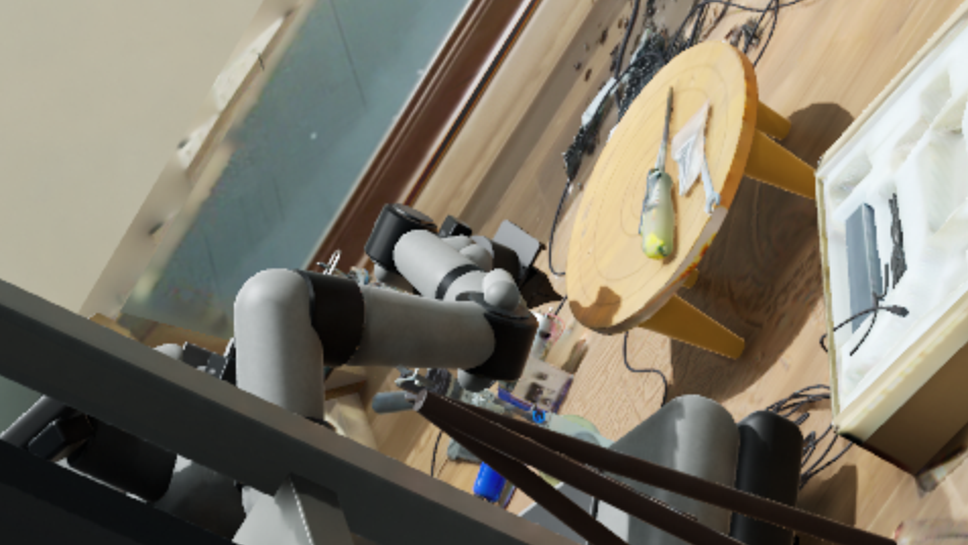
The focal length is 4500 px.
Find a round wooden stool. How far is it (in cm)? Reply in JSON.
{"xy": [627, 275], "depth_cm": 485.6}
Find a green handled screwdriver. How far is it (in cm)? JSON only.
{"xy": [663, 236], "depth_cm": 476.7}
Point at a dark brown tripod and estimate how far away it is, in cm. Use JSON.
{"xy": [505, 446], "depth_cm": 411.3}
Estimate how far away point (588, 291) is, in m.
4.926
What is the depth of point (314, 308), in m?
4.271
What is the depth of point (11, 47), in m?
5.290
